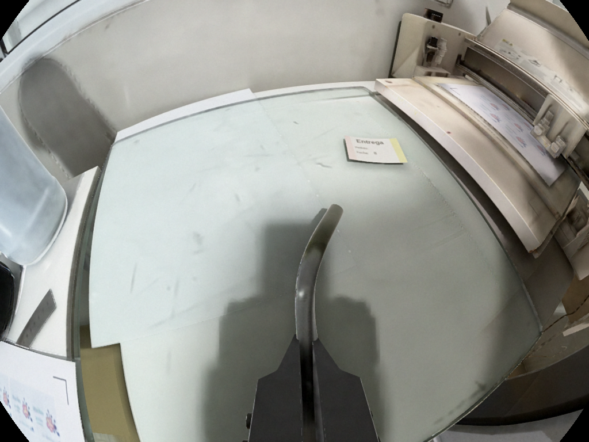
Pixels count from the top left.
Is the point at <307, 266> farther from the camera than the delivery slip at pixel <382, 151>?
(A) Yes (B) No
(B) No
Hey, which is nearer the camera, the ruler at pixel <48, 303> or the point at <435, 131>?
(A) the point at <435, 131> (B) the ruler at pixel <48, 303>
(B) the ruler at pixel <48, 303>
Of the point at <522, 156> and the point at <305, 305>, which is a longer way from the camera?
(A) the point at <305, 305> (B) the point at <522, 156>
(B) the point at <522, 156>
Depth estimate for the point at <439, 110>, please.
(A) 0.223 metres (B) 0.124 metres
(A) 0.223 metres
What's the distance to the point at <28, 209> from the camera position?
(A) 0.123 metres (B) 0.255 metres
(A) 0.123 metres
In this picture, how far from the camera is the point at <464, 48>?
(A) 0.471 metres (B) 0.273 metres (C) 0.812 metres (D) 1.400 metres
(B) 0.273 metres
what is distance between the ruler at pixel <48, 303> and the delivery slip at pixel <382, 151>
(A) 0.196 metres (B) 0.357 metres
(B) 0.357 metres
